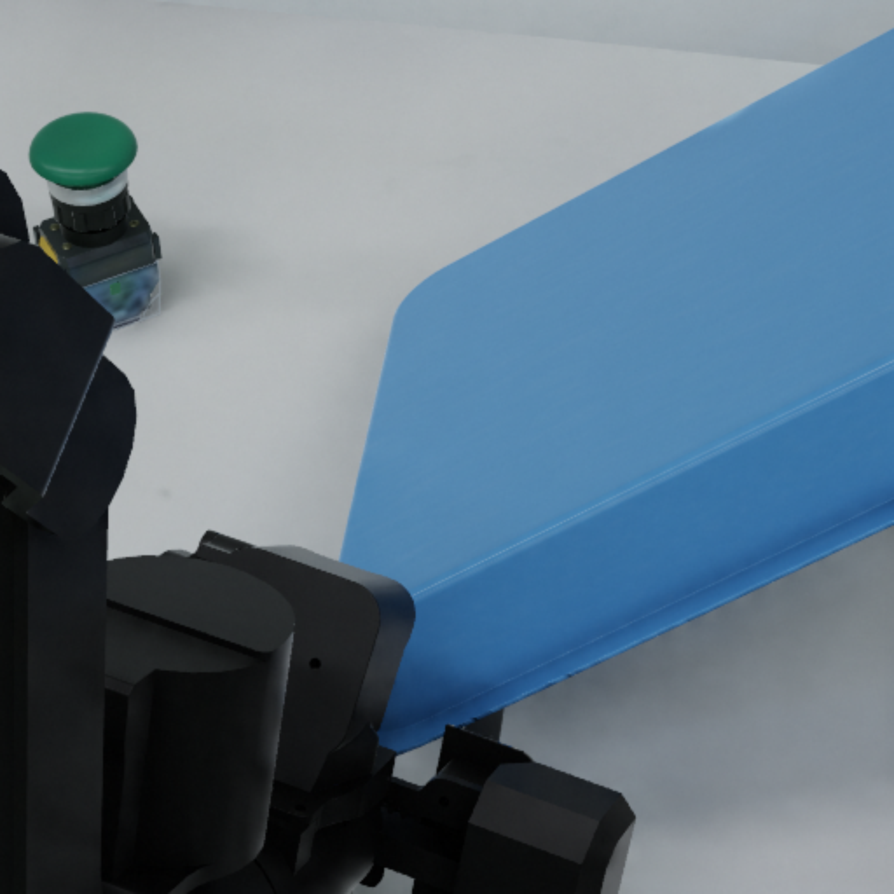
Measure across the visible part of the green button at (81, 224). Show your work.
Physical size ≈ 4.1 cm
Edges: (33, 235), (141, 211)
Size in the image = √((141 - 33)² + (235 - 211)²) = 111 px
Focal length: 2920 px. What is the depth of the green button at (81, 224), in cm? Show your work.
Distance = focal length · physical size / size in the image = 2920 · 4.1 / 111 = 107.9 cm
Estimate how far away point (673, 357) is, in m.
0.88
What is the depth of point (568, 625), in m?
0.84
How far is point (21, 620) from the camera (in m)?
0.58
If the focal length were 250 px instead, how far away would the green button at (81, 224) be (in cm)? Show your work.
Distance = focal length · physical size / size in the image = 250 · 4.1 / 111 = 9.2 cm
